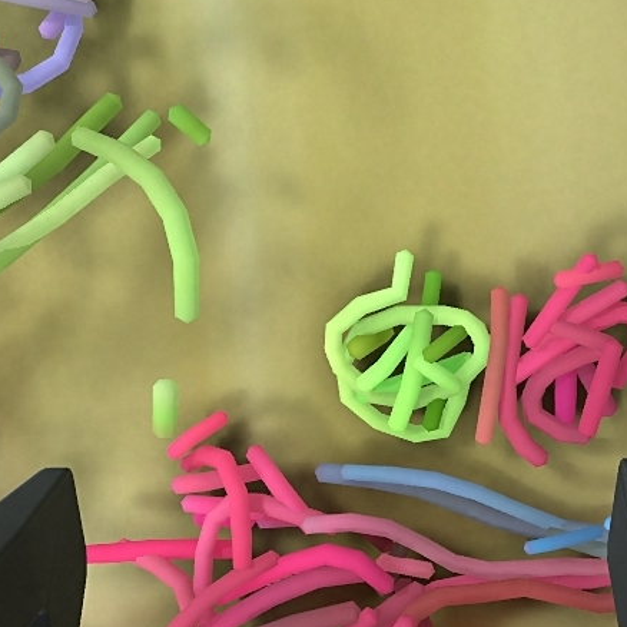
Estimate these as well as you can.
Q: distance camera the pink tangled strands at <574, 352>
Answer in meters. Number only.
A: 0.275
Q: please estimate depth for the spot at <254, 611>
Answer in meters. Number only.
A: 0.275
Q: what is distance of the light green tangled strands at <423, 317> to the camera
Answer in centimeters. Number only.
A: 27.1
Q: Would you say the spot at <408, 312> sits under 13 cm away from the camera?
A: no
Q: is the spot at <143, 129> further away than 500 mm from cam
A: no
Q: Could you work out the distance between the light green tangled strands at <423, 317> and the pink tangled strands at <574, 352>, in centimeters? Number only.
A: 4.0
